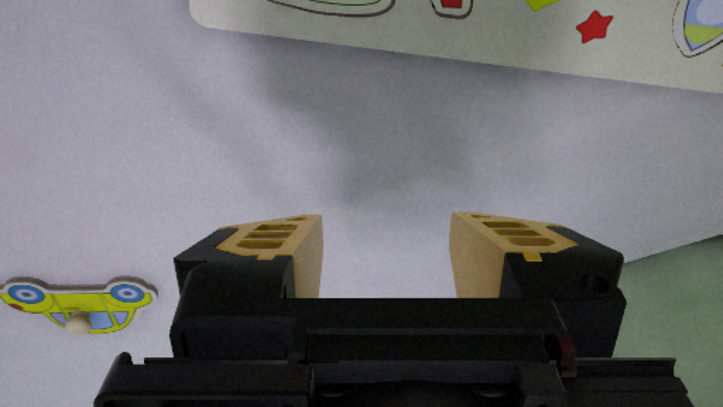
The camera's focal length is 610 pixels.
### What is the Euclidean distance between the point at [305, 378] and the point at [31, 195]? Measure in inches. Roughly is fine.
About 8 in

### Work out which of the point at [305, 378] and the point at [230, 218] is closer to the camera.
The point at [305, 378]

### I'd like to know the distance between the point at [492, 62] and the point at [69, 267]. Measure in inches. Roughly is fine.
About 9 in

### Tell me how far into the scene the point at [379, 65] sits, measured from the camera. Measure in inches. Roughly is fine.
About 9 in

